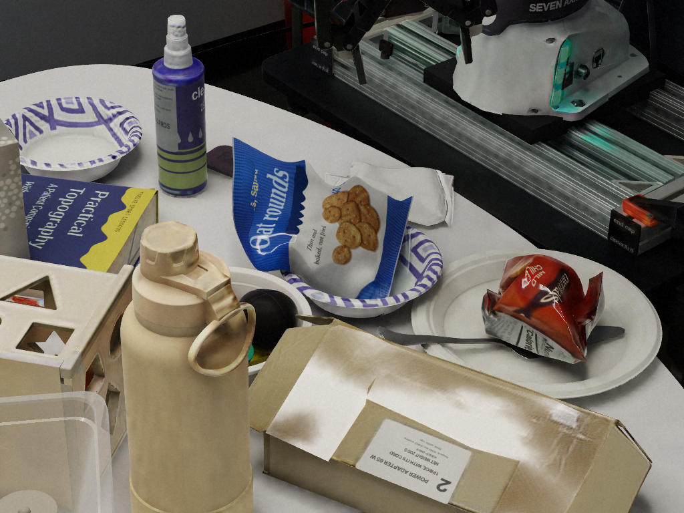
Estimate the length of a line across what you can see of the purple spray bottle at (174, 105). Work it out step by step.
True size ≈ 5.0 cm
Edges: (154, 106), (205, 104)
Apparent size = √((205 - 154)² + (106 - 104)²) = 51 px
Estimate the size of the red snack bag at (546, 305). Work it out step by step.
True size ≈ 10.3 cm
Edges: (486, 289), (598, 320)
Apparent size = √((598 - 486)² + (320 - 289)²) = 116 px
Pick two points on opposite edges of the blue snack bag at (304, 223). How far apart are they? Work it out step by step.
True size ≈ 16.9 cm
Edges: (231, 200), (399, 253)
Apparent size = √((399 - 231)² + (253 - 200)²) = 176 px
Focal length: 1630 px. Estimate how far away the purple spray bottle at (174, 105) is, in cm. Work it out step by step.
Distance = focal length · true size / apparent size = 1630 · 5.0 / 51 = 159.8 cm
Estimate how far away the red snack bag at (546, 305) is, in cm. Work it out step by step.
Distance = focal length · true size / apparent size = 1630 · 10.3 / 116 = 144.7 cm
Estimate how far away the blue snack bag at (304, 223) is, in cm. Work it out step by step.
Distance = focal length · true size / apparent size = 1630 · 16.9 / 176 = 156.5 cm
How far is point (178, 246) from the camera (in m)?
1.121
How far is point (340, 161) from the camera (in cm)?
172.6
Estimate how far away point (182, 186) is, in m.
1.654
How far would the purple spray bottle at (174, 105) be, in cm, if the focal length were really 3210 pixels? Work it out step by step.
Distance = focal length · true size / apparent size = 3210 · 5.0 / 51 = 314.7 cm
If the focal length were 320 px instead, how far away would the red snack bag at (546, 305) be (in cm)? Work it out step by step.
Distance = focal length · true size / apparent size = 320 · 10.3 / 116 = 28.4 cm
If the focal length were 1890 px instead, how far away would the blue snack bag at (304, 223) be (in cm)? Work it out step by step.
Distance = focal length · true size / apparent size = 1890 · 16.9 / 176 = 181.5 cm
